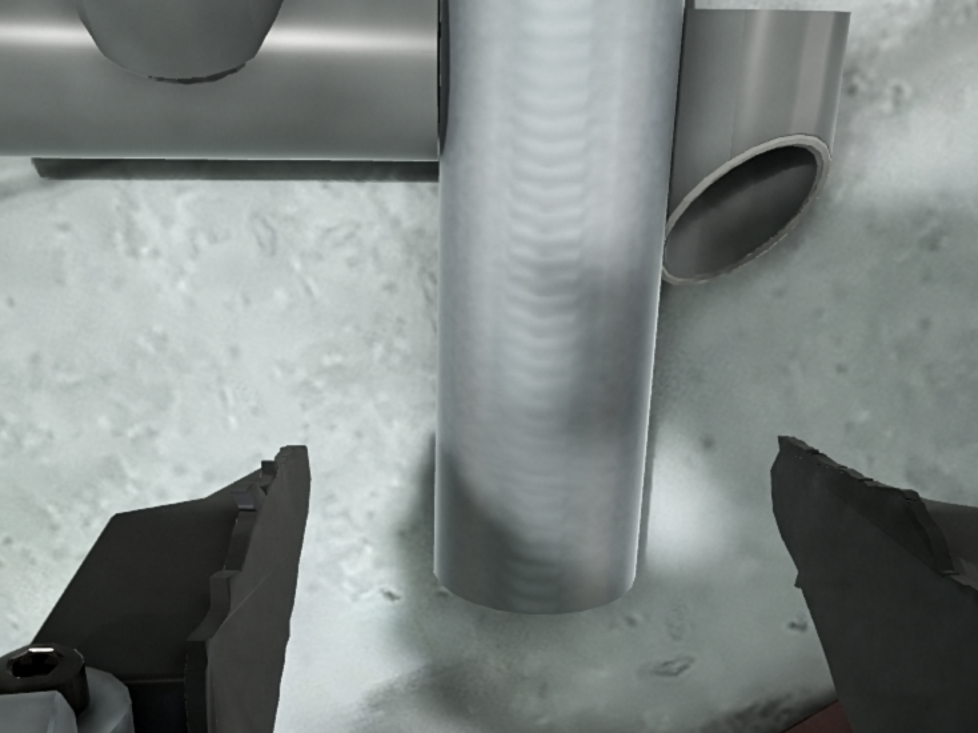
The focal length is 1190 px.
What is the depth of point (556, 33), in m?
0.14
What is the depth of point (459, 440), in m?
0.16
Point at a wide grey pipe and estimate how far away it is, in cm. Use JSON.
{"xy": [530, 249], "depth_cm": 14.8}
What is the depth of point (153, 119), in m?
0.15
